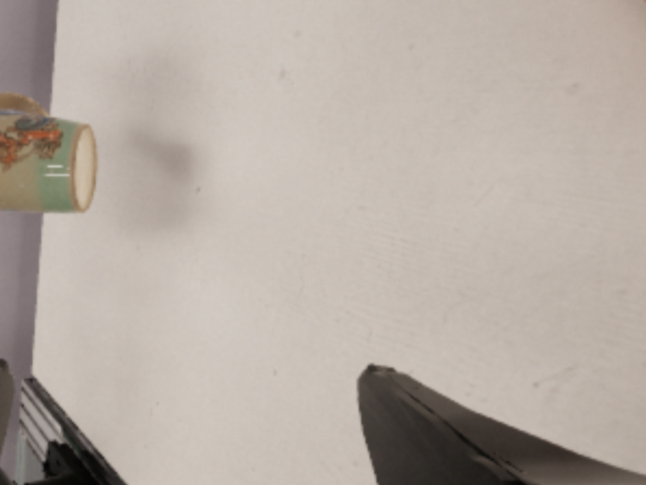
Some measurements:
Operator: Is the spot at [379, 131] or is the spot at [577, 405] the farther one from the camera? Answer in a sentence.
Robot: Measured from the camera, the farther of the spot at [379, 131] and the spot at [577, 405] is the spot at [379, 131].
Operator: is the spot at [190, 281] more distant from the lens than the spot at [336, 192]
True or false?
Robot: true
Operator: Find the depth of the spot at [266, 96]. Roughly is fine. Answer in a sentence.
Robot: The distance from the camera to the spot at [266, 96] is 0.47 metres.
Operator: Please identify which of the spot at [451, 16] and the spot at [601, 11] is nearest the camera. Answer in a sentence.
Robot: Between the spot at [451, 16] and the spot at [601, 11], the lens is nearest to the spot at [601, 11].
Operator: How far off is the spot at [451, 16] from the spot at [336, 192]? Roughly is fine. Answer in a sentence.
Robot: The actual distance between the spot at [336, 192] and the spot at [451, 16] is close to 0.12 metres.
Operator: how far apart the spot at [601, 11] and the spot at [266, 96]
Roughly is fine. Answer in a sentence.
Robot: Between the spot at [601, 11] and the spot at [266, 96], the distance is 0.23 metres.
